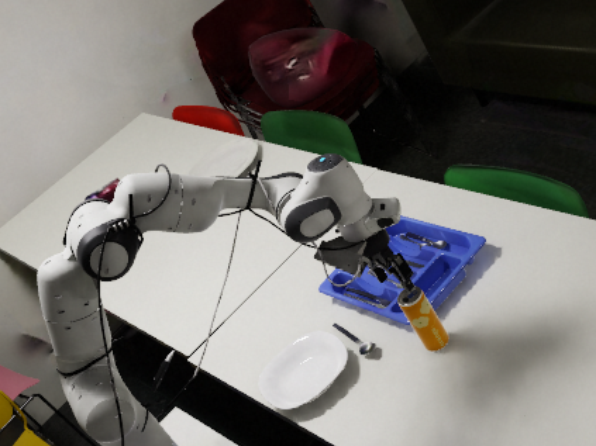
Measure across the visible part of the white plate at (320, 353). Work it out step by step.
True span: about 21.3 cm
Edges: (269, 403), (336, 337)
Span in pixels = sqrt((336 - 269)^2 + (403 - 337)^2) = 94 px
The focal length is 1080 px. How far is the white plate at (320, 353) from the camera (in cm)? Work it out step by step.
Depth = focal length * true span / span in pixels = 1080 * 21.3 / 94 = 244.7 cm
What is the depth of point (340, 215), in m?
2.079
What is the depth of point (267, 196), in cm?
211.8
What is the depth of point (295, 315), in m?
2.647
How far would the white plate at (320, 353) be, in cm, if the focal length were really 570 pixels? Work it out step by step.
Depth = focal length * true span / span in pixels = 570 * 21.3 / 94 = 129.2 cm
